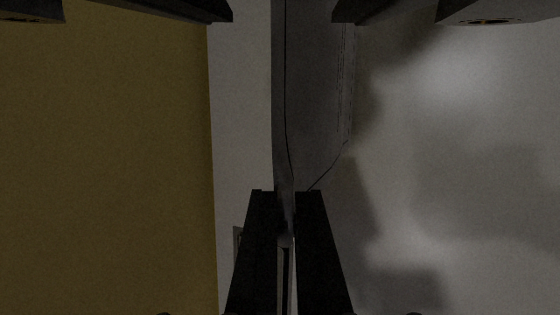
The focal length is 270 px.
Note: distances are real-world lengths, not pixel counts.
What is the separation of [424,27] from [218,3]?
385 millimetres

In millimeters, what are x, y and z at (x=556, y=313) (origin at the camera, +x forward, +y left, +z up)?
(379, -389, -219)

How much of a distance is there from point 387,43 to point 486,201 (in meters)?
0.266

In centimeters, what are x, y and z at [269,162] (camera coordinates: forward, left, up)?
(51.0, 1.9, -0.9)

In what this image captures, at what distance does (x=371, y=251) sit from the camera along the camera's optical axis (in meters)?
0.469

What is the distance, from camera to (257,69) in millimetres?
478

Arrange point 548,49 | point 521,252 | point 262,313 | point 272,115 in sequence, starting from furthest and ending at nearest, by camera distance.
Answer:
1. point 521,252
2. point 548,49
3. point 272,115
4. point 262,313

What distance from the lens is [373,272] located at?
476mm

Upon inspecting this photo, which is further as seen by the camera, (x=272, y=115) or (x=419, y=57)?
(x=419, y=57)

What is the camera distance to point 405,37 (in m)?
0.378

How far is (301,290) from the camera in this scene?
0.306 ft

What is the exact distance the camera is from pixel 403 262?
0.450m

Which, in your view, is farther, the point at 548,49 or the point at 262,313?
the point at 548,49

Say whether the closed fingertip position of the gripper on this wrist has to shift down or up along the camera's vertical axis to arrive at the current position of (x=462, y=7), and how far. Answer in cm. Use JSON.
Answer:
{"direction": "up", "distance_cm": 3.9}

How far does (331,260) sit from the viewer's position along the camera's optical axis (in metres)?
0.101

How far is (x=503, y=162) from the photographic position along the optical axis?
0.365 m

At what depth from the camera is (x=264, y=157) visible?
1.680ft

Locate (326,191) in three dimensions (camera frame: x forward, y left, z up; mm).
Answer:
(477, -83, -59)

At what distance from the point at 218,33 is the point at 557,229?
23.37 inches

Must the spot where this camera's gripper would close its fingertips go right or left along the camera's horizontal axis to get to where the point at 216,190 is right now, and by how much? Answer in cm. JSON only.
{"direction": "left", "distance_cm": 13.8}

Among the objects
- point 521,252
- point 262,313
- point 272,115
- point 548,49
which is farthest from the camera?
point 521,252

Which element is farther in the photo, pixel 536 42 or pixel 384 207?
pixel 384 207

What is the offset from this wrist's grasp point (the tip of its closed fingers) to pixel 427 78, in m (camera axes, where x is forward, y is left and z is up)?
(0.244, -0.204, 0.137)

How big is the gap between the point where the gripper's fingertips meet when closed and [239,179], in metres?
0.422

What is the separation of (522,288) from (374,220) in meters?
0.218

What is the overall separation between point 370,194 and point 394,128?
11.5 cm

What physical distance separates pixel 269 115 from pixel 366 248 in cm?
28.9
